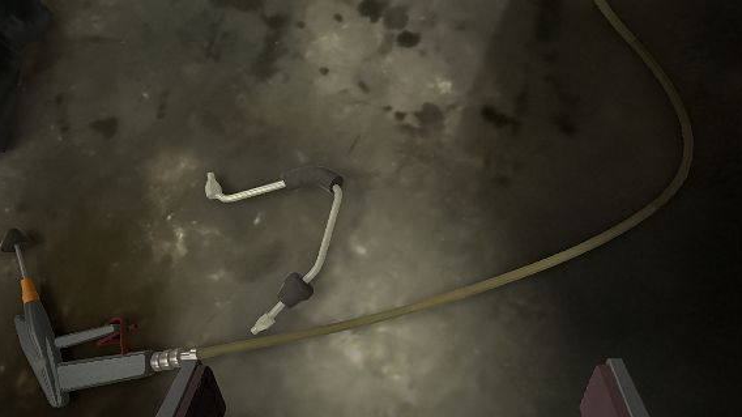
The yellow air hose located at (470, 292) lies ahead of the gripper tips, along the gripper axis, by 12in.
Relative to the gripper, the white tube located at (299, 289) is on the left.
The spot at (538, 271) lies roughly 17in from the fingertips.
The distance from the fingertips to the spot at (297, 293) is 15in.
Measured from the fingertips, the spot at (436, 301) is 16in away.
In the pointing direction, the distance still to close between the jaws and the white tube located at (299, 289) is 11in.
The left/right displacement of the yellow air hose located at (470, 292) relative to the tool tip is 3in right.
